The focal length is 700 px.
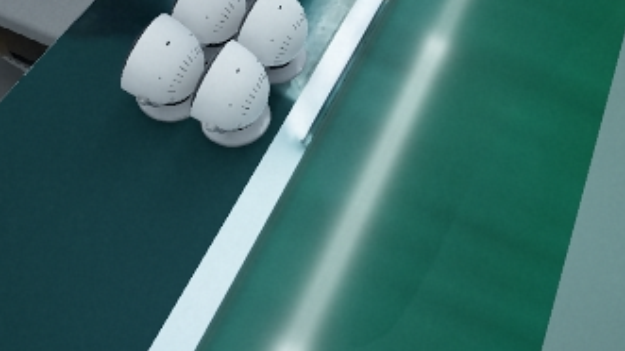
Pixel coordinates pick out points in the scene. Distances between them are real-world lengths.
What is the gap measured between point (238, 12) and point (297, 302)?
1.360ft

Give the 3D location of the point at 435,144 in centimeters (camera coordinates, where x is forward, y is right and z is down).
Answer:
(104.1, 18.3, -4.5)

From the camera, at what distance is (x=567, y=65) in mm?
1105

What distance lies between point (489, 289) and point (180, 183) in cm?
44.2

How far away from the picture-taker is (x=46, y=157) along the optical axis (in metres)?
1.031

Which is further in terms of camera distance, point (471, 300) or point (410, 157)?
point (410, 157)

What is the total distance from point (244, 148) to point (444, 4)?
41.7cm

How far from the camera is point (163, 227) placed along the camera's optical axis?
98.8 cm

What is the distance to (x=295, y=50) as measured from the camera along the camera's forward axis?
3.350 ft

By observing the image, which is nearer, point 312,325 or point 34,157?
point 312,325

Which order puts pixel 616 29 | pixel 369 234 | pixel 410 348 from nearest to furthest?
pixel 410 348
pixel 369 234
pixel 616 29

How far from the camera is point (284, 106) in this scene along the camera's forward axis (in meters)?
1.066

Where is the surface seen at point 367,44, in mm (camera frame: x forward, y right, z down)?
(1118, 87, -210)

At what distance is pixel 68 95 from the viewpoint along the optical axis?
1.073m

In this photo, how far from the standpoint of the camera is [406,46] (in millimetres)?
1118

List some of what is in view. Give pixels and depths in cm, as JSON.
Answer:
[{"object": "green conveyor belt", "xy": [348, 342], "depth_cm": 92.1}]

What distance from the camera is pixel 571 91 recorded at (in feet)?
3.552

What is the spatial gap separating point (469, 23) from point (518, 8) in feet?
0.329
